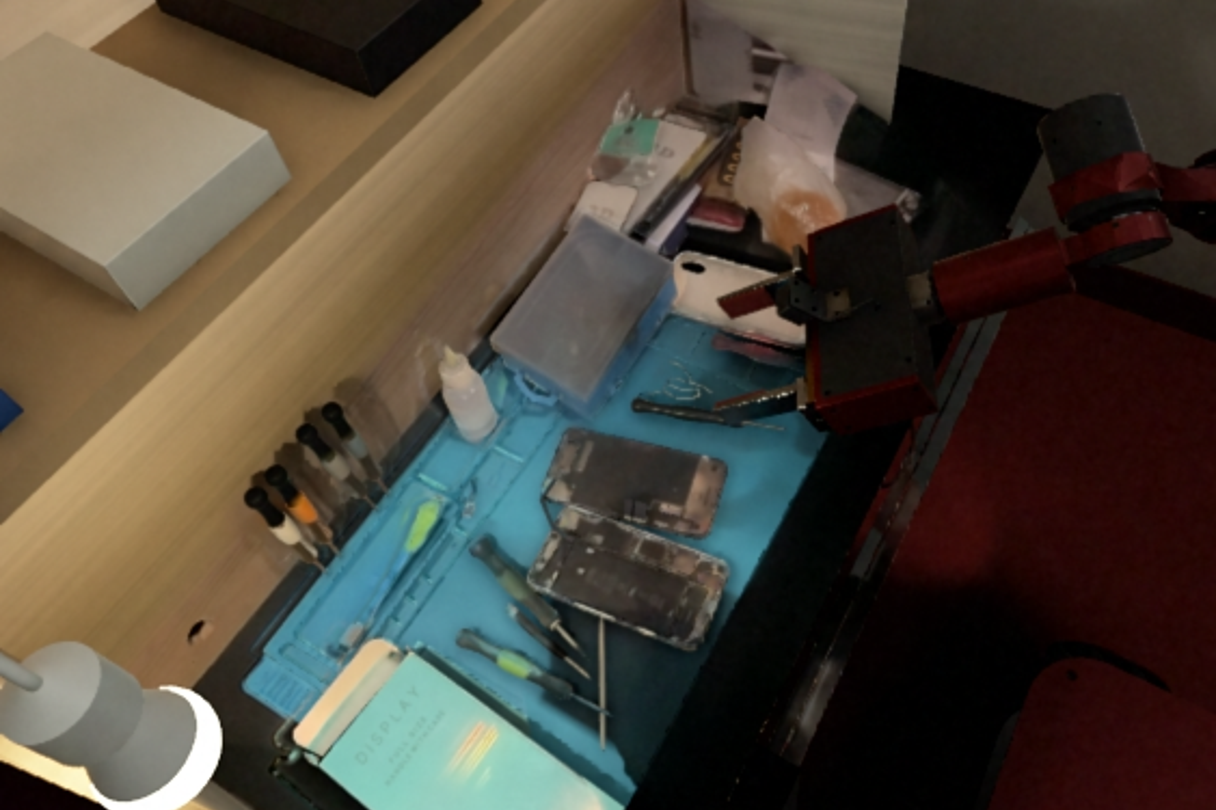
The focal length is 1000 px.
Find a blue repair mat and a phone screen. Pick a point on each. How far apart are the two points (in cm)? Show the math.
Blue repair mat: at (467, 588), depth ≈ 82.4 cm
Phone screen: at (588, 463), depth ≈ 88.6 cm
Difference in the image plane ≈ 13.2 cm
Depth difference = 88.6 - 82.4 = 6.2 cm
Distance = √(difference in the image plane² + depth difference²) = √(13.2² + 6.2²) = 14.6 cm
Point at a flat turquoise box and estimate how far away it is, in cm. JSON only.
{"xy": [495, 776], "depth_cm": 70.0}
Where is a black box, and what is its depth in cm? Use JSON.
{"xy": [361, 37], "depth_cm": 46.8}
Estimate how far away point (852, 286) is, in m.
0.72
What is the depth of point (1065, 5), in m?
1.51
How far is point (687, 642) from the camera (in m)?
0.78
